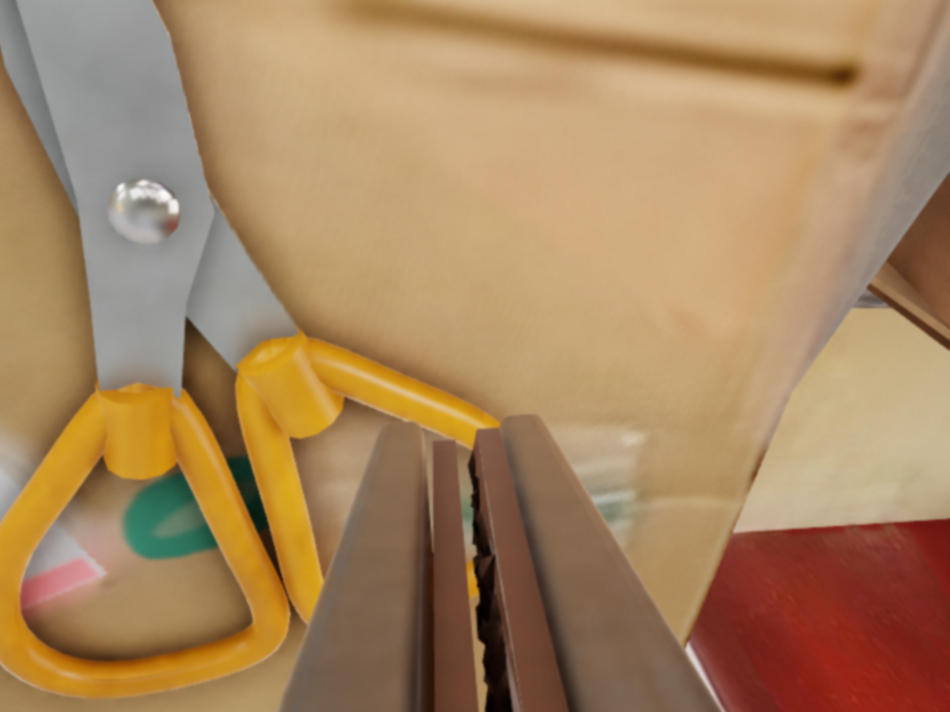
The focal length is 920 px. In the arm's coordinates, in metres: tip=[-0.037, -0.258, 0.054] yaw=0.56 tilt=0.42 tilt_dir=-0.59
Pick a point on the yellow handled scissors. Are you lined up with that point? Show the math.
Yellow handled scissors: at (83, 109)
Spot straight below the gripper: (355, 214)
Offset right in the image ≈ -0.034 m
Offset up in the image ≈ 0.025 m
Image right, in the arm's axes = (cos(yaw), sin(yaw)) = (cos(0.56), sin(0.56)) = (0.847, 0.531)
Image up, in the arm's axes = (-sin(yaw), cos(yaw)) = (-0.531, 0.847)
Move = offset right × image right + offset up × image up = -0.034 × (0.847, 0.531) + 0.025 × (-0.531, 0.847) = (-0.042, 0.003) m
Goal = tip + move = (-0.037, -0.258) + (-0.042, 0.003) = (-0.079, -0.255) m
Distance to move = √((-0.042)² + 0.003²) = 0.042 m
Lined up (within 0.02 m)? 0.042 ≥ 0.02, so no
